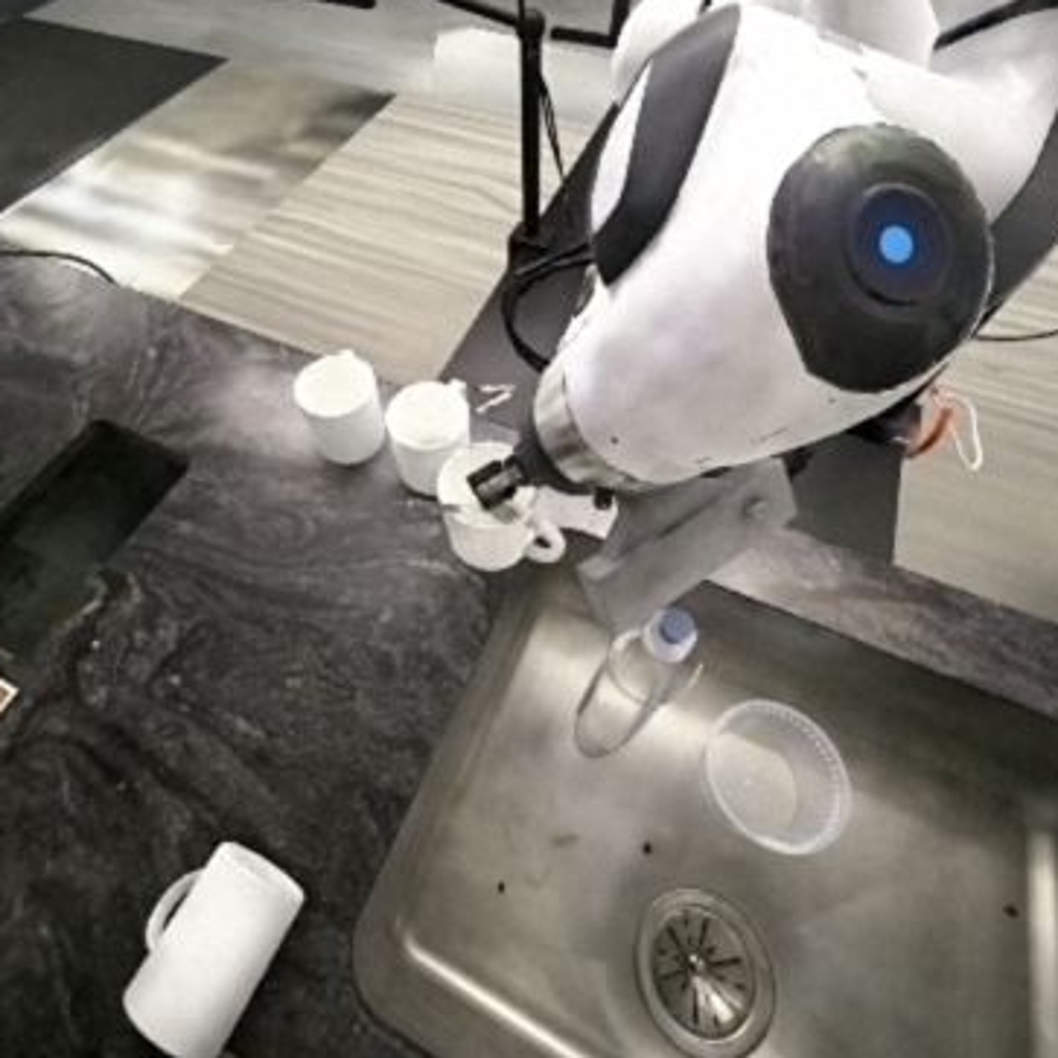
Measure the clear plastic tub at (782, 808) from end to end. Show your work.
True size ≈ 12.7 cm
Edges: (746, 835), (810, 720)
Size in pixels = √((810 − 746)² + (835 − 720)²) = 132 px
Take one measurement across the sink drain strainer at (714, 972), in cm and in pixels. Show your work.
True size ≈ 8.0 cm
Edges: (656, 972), (751, 972)
Size in pixels = 751 − 656 = 95 px
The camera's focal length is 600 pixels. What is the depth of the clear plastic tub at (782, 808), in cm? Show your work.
Depth = focal length × true size ÷ size in pixels = 600 × 12.7 ÷ 132 = 57.7 cm
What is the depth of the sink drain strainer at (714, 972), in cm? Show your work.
Depth = focal length × true size ÷ size in pixels = 600 × 8.0 ÷ 95 = 50.5 cm
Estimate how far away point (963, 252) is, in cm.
15.9
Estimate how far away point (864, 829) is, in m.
0.55
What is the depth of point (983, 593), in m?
1.40
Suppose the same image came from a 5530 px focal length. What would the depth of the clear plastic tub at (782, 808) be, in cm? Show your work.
Depth = focal length × true size ÷ size in pixels = 5530 × 12.7 ÷ 132 = 532.1 cm
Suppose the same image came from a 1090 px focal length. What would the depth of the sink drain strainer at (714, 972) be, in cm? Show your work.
Depth = focal length × true size ÷ size in pixels = 1090 × 8.0 ÷ 95 = 91.8 cm
